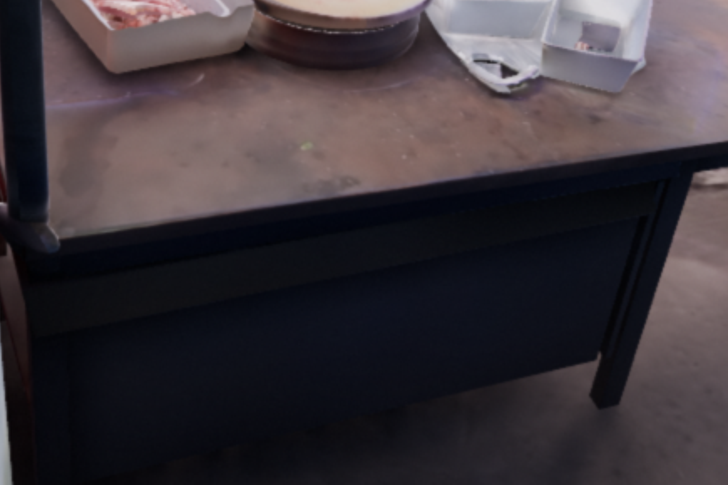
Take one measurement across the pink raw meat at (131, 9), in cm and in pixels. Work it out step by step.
True size: about 14.2 cm
Edges: (99, 6), (172, 14)
Apparent size = sqrt((172 - 99)^2 + (14 - 6)^2) = 73 px
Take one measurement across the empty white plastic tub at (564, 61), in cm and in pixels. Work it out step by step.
True size: about 21.8 cm
Edges: (547, 21), (645, 39)
Apparent size = sqrt((645 - 547)^2 + (39 - 21)^2) = 100 px
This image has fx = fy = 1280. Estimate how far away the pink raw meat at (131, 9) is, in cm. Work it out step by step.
Distance from the camera = focal length * true size / apparent size = 1280 * 14.2 / 73 = 249.0 cm
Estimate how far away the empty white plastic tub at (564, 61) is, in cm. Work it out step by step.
Distance from the camera = focal length * true size / apparent size = 1280 * 21.8 / 100 = 279.0 cm
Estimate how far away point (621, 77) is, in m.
2.628
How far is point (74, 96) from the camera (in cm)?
235.5
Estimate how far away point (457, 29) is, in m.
2.749
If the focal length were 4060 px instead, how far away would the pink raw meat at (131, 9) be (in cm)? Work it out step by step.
Distance from the camera = focal length * true size / apparent size = 4060 * 14.2 / 73 = 789.8 cm
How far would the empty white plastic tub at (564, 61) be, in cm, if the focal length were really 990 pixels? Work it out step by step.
Distance from the camera = focal length * true size / apparent size = 990 * 21.8 / 100 = 215.8 cm
